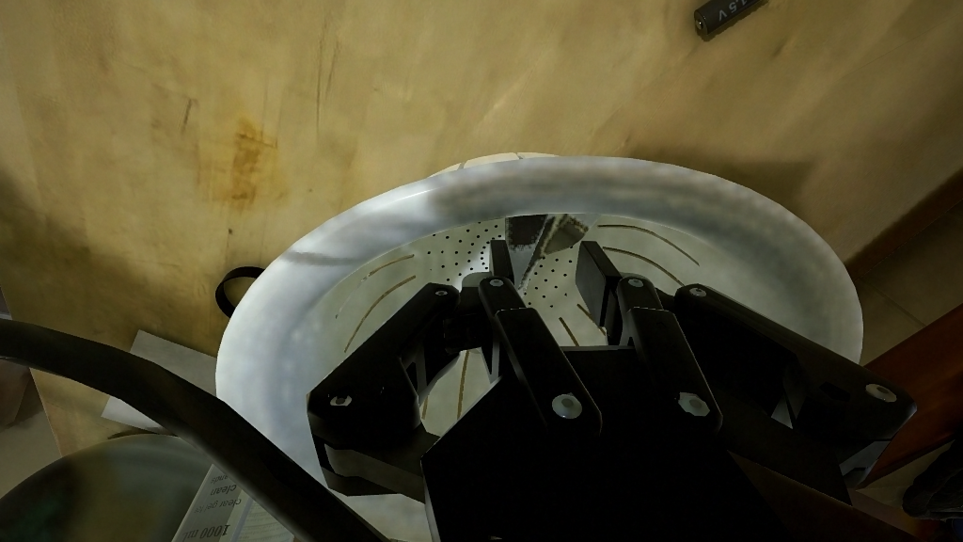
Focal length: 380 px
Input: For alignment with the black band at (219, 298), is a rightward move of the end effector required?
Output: no
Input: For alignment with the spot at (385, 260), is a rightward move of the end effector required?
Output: no
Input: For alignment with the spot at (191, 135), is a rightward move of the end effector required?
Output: no
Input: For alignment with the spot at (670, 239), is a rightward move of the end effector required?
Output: yes
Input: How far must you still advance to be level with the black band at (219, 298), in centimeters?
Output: That'd be 11.2 cm.
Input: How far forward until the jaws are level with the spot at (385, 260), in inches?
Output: Around 3.0 in forward.
